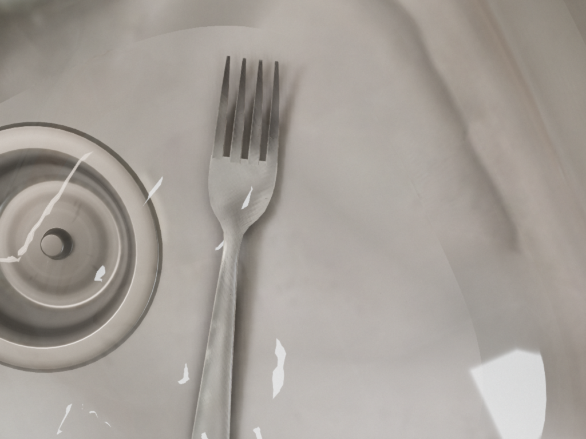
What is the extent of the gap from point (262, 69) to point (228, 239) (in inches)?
2.42

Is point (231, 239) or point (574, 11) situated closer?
point (574, 11)

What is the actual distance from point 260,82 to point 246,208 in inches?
1.80

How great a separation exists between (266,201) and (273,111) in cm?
3.2

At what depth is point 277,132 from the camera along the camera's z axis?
0.765ft

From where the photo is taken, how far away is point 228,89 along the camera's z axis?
231mm

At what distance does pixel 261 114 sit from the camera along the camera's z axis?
0.232 meters

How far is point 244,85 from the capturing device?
229 mm

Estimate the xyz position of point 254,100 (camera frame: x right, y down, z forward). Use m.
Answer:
(-0.014, -0.043, 0.231)

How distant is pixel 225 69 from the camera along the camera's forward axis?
0.228 m

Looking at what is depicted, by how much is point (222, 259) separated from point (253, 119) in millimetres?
51

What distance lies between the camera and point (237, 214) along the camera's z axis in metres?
0.236

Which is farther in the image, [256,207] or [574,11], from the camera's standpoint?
[256,207]

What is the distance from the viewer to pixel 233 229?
234 millimetres

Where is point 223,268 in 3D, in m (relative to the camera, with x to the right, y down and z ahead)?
(-0.025, 0.018, 0.234)

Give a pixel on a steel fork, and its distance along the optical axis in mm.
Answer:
(242, 218), 235 mm

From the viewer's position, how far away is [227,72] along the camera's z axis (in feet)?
0.748
